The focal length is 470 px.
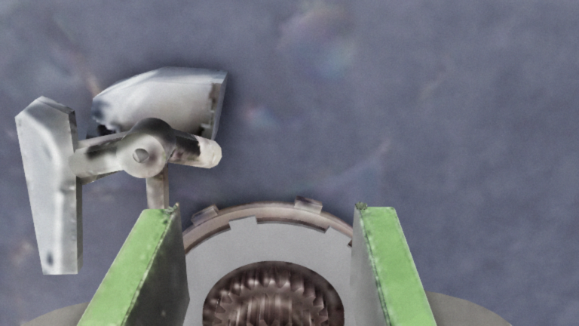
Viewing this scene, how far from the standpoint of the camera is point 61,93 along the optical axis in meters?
0.179

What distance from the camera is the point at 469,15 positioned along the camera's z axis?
0.553ft

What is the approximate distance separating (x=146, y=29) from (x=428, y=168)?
0.396ft

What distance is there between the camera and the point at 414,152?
189 millimetres

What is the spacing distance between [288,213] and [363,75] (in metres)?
0.062

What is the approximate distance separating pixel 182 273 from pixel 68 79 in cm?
11.3

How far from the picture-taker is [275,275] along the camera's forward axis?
200 millimetres

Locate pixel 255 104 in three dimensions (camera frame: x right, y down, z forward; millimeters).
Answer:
(-13, -22, 181)

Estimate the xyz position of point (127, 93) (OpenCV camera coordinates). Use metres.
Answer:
(-0.052, -0.022, 0.154)

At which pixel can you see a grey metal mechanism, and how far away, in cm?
(141, 124), 12.0 cm

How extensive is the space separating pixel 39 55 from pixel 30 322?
0.434 feet

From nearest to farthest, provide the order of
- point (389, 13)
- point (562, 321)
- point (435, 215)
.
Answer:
point (389, 13) → point (435, 215) → point (562, 321)

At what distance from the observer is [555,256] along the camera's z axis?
209mm

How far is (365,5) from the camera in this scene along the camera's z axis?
0.548 ft

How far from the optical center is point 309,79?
0.582 feet

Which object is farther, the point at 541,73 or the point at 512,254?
the point at 512,254

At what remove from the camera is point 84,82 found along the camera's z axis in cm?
17.7

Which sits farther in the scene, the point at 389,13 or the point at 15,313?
the point at 15,313
